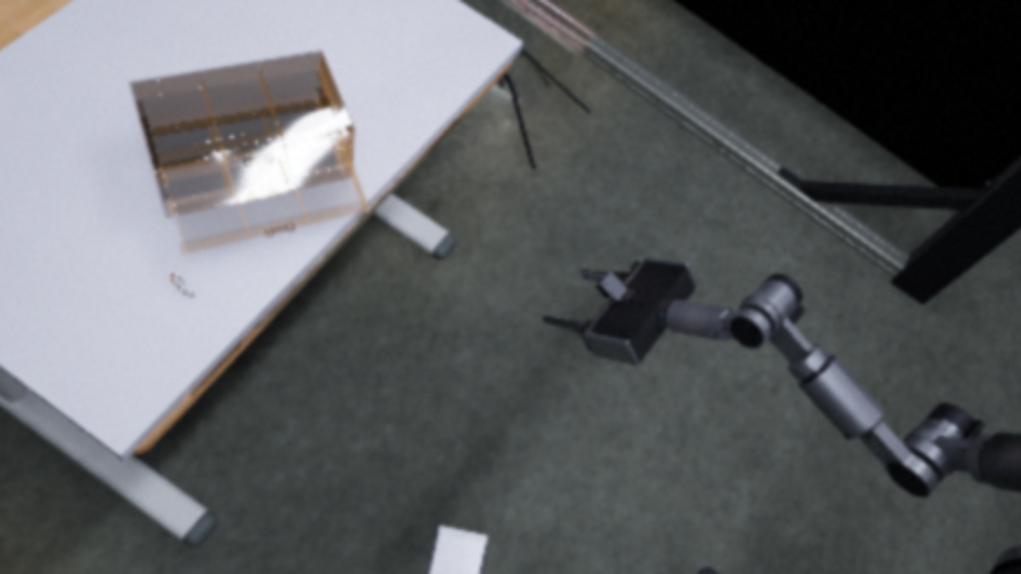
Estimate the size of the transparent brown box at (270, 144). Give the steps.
True size: about 23.5 cm
Opposite edges: (152, 169), (353, 128)
Size in pixels = sqrt((353 - 152)^2 + (169 - 128)^2) = 205 px
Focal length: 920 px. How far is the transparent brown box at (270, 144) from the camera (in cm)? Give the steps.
Depth = focal length * true size / size in pixels = 920 * 23.5 / 205 = 105.5 cm
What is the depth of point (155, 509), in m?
1.51
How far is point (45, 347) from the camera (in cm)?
103.0
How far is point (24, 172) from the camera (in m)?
1.12
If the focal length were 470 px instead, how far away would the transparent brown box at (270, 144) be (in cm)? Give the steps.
Depth = focal length * true size / size in pixels = 470 * 23.5 / 205 = 53.9 cm
